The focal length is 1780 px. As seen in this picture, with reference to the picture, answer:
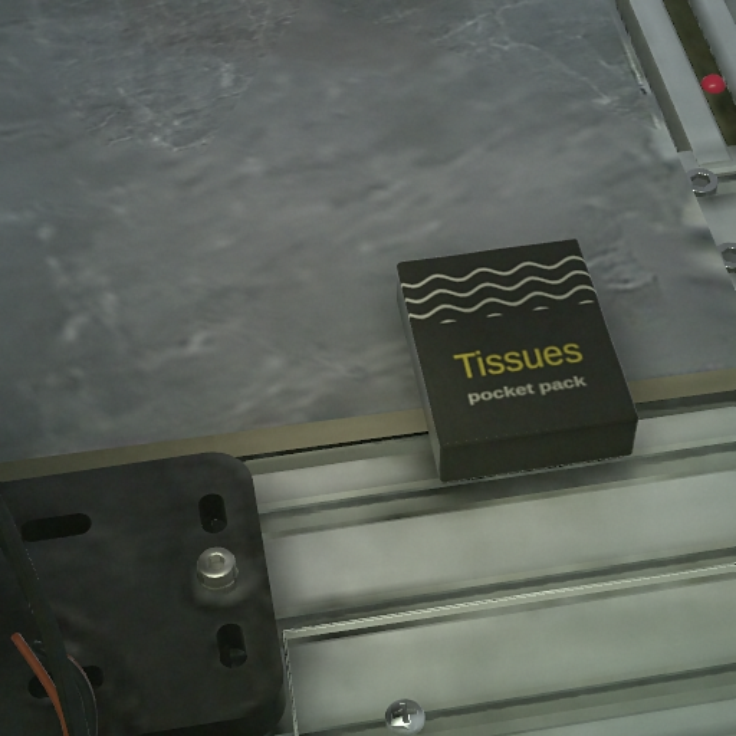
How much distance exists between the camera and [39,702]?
0.37 metres

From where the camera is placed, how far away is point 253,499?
40.0 centimetres

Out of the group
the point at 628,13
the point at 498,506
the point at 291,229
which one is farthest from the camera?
the point at 628,13

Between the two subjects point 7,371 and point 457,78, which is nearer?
point 7,371

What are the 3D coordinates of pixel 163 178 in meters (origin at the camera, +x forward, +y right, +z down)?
(0.491, -0.057, -0.052)

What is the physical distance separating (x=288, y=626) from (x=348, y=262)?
0.349ft

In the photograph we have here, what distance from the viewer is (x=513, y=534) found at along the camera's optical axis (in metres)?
0.42

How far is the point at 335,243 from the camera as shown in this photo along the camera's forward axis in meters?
0.47

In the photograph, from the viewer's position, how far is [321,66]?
520 millimetres

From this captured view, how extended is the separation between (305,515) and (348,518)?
0.01m

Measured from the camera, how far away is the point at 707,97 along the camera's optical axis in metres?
0.53

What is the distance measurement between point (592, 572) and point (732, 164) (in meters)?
0.15

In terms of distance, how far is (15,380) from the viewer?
1.460ft

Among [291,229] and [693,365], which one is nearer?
[693,365]

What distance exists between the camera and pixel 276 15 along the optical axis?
53.6 cm

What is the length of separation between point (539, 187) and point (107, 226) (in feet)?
0.39

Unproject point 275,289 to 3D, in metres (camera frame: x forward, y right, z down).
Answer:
(0.464, -0.024, -0.020)
